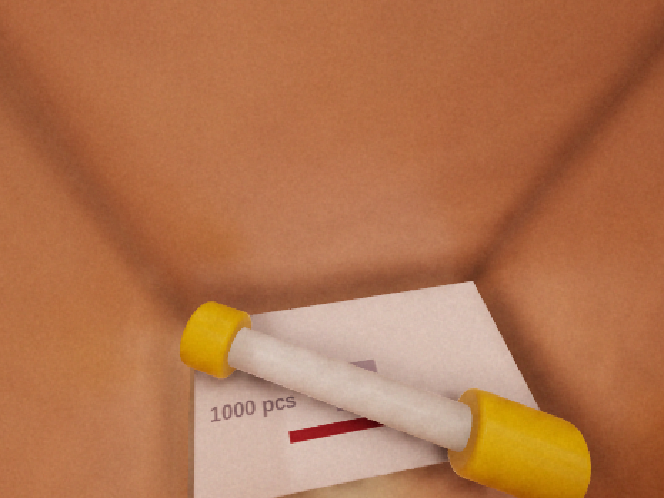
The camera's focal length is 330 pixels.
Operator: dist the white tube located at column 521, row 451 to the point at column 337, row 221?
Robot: 0.047 m
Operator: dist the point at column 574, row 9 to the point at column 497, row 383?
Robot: 0.062 m
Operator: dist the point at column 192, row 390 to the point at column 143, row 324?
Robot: 0.029 m
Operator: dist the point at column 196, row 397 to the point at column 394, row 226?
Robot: 0.053 m
